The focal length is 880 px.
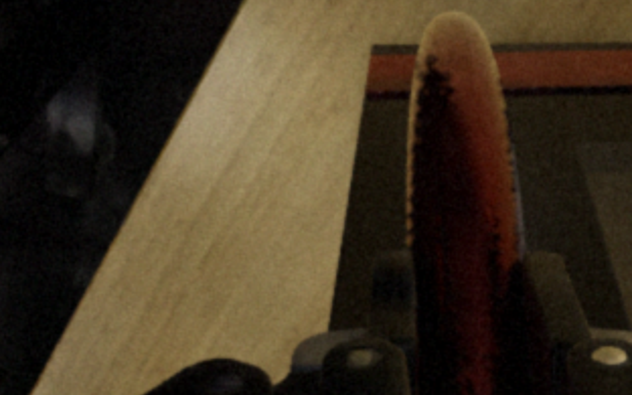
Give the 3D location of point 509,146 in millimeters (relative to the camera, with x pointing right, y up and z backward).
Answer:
(43, 11, -193)

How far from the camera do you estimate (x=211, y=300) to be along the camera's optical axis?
0.47 m

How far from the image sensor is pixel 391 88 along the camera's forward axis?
1.021ft

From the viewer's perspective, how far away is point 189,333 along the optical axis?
1.599 feet

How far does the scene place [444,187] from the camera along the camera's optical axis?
0.18 m

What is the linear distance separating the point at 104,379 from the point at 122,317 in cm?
4.8

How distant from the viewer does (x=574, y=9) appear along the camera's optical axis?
363 millimetres

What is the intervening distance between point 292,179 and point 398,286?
277 millimetres

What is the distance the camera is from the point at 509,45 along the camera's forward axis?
0.34 meters

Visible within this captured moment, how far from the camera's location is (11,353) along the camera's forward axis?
1.67 meters

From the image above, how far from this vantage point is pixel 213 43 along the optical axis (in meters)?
1.29

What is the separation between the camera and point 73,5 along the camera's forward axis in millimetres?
1113

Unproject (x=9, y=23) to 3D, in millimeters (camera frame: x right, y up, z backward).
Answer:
(-441, 254, -1320)

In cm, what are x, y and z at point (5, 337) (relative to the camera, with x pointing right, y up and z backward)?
(-54.2, -24.2, -165.4)

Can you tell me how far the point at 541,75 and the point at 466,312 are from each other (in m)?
0.18

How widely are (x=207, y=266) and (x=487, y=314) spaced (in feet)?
1.06
